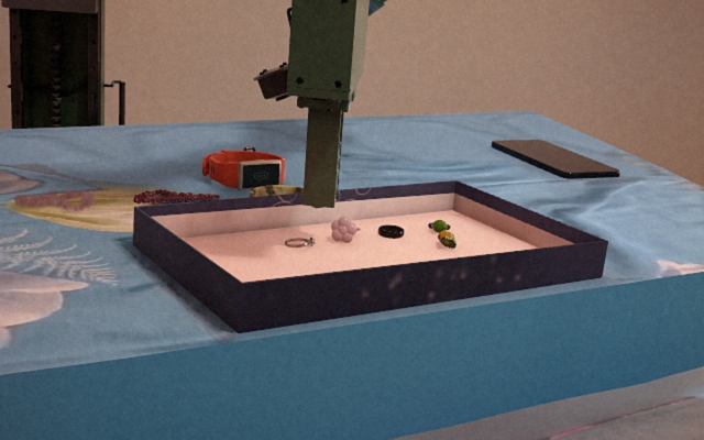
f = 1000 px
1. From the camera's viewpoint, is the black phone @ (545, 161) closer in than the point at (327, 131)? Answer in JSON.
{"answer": false}
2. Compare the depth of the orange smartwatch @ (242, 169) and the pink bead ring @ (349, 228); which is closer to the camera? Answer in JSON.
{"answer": "pink bead ring"}
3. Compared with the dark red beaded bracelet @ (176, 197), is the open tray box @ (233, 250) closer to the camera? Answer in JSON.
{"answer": true}
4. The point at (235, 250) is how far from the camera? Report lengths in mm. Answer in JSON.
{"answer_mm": 759}
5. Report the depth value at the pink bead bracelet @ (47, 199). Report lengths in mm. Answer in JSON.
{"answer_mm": 839}
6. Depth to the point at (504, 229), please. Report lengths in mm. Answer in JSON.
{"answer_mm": 856}
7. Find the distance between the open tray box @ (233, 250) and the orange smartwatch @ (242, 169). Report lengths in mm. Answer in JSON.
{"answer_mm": 182}
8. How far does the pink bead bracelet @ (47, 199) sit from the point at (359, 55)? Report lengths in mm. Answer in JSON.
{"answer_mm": 297}
